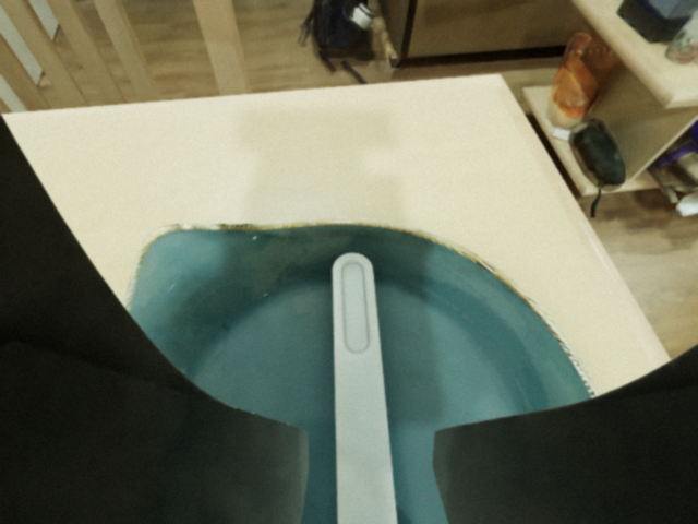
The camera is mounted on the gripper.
- Need depth of point x=430, y=73 from the camera.
- approx. 1529 millimetres
- Could you tell me how far apart point x=430, y=73 and point x=350, y=110 really are?
- approx. 1500 millimetres
- Tell me how far into the scene the utensil near x=352, y=356 sits, measured from the camera.
- approx. 139 millimetres
- Let me know the depth of point x=581, y=161.
- approx. 1087 millimetres
- Which lies at the greater depth: point x=374, y=188 or point x=397, y=59?
- point x=397, y=59
- How far from the camera would you say point x=399, y=12 is?
- approx. 1392 millimetres
- nearer the camera? point x=605, y=289 or point x=350, y=110
- point x=605, y=289
- I'm wondering how far the utensil near x=352, y=356 is from point x=397, y=59.
- approx. 1642 millimetres
